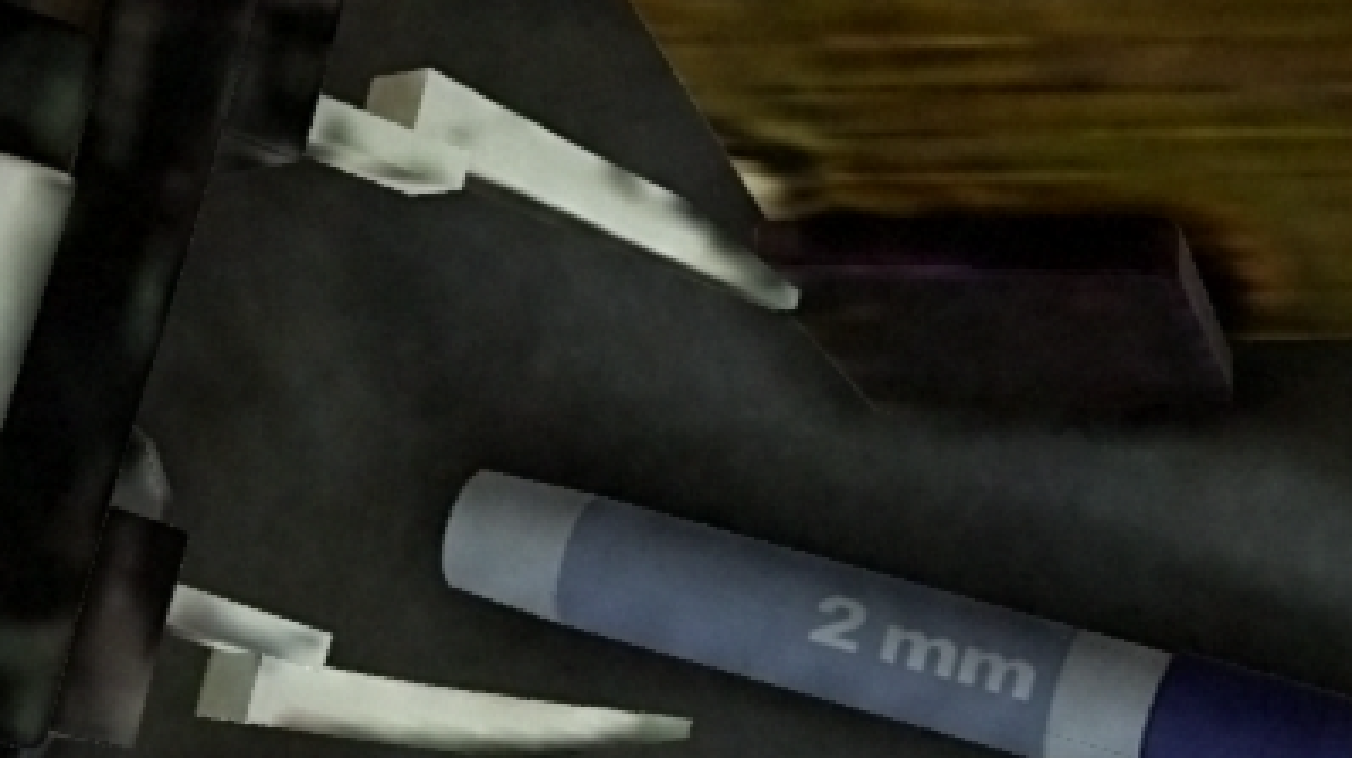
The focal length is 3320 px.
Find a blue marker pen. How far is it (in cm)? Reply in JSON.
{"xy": [653, 586], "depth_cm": 39.9}
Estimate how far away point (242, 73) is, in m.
0.323
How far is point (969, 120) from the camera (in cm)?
34.3
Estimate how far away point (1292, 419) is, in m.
0.401
